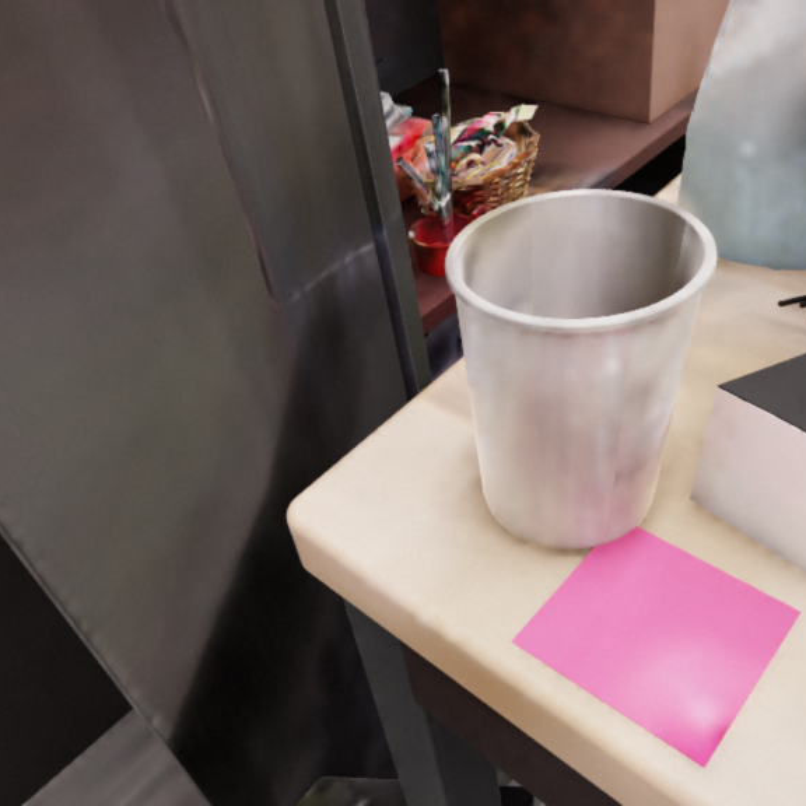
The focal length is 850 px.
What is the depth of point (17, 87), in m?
0.449
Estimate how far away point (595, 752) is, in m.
0.295
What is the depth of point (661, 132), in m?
1.066
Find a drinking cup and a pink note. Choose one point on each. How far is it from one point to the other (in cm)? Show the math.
Drinking cup: at (588, 384), depth ≈ 28.3 cm
Pink note: at (683, 686), depth ≈ 29.7 cm
Gap in the image plane ≈ 11.2 cm
Depth gap = 29.7 - 28.3 = 1.4 cm
Distance = sqrt(gap in the image plane^2 + depth gap^2) = sqrt(11.2^2 + 1.4^2) = 11.3 cm
